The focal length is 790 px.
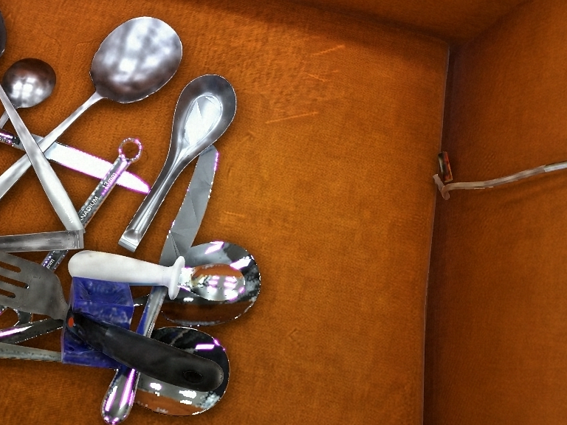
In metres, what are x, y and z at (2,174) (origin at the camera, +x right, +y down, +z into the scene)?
(-0.211, -0.029, 0.585)

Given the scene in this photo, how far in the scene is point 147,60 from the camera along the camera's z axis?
63.6cm

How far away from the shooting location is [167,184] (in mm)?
607

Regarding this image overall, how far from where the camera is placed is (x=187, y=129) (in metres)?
0.620

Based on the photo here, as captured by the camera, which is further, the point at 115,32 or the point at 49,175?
the point at 115,32

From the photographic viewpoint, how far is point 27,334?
0.553m

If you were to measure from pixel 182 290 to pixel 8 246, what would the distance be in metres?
0.133

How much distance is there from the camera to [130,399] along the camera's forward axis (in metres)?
0.536

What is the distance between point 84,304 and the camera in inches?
20.23

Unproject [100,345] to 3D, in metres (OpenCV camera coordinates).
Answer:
(-0.122, 0.089, 0.521)

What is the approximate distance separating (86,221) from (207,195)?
9.3cm

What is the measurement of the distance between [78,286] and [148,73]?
194 millimetres

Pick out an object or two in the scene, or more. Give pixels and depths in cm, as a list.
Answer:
- silver serving spoon (135, 72): 63.4 cm
- table knife (179, 234): 58.9 cm
- small silver spoon (24, 77): 61.2 cm
- black handled turner (101, 319): 52.1 cm

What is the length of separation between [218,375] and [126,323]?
2.83 inches

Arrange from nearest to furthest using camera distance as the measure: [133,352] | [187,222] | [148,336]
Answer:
1. [133,352]
2. [148,336]
3. [187,222]

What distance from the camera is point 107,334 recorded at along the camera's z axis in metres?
0.518

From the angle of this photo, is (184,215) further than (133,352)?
Yes

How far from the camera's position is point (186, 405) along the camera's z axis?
554 mm
